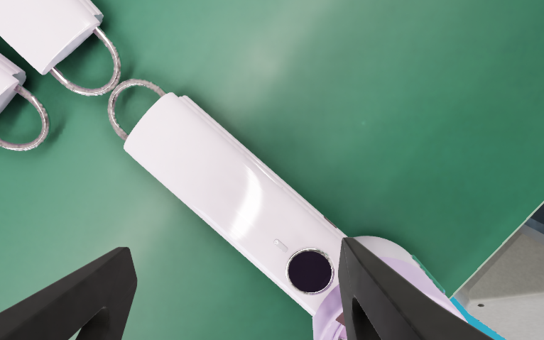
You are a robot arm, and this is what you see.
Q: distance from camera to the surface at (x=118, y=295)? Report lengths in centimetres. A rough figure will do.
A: 8
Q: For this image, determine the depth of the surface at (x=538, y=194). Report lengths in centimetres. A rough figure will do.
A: 17
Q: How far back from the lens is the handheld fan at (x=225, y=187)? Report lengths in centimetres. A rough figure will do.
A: 14
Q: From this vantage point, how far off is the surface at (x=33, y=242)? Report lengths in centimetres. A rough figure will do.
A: 18
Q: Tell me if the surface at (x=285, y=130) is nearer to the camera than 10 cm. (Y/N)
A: N
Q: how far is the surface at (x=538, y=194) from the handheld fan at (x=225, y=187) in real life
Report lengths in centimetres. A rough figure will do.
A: 17
